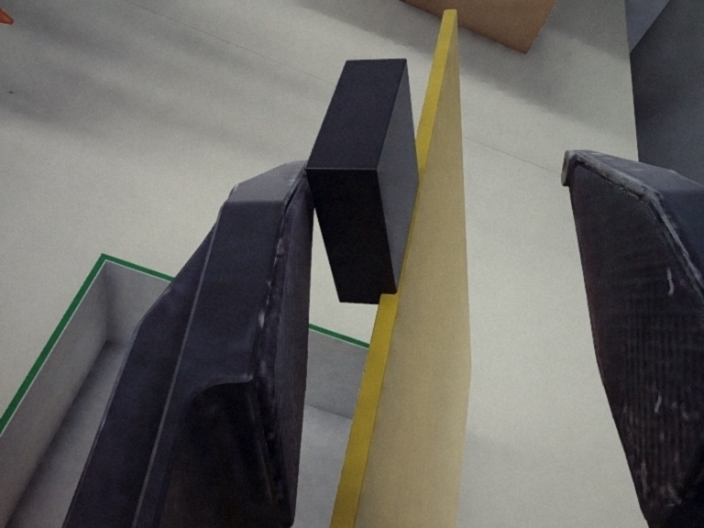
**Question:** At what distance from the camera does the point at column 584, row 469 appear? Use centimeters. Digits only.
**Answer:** 32.9

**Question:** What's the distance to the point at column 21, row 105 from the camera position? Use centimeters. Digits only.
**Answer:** 36.9

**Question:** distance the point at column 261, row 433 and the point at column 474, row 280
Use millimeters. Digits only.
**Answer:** 334

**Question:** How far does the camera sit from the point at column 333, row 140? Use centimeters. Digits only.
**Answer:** 8.7

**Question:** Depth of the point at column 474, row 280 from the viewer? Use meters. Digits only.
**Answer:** 0.386

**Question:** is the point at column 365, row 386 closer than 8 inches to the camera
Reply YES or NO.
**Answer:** YES

